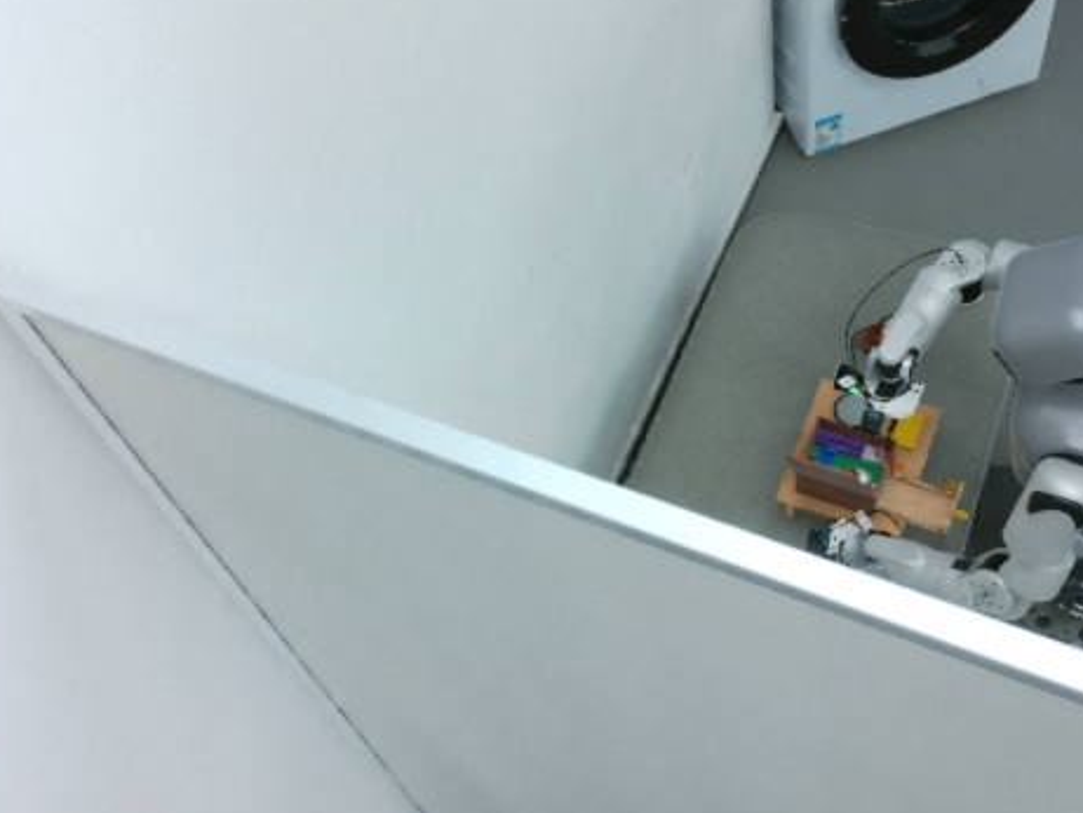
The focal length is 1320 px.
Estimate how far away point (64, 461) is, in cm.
116.3
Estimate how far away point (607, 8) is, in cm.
203.4
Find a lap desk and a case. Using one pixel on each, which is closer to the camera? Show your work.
Lap desk: at (926, 433), depth ≈ 218.8 cm
Case: at (839, 473), depth ≈ 197.6 cm
Depths: 197.6 < 218.8
Answer: case
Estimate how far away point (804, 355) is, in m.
2.411
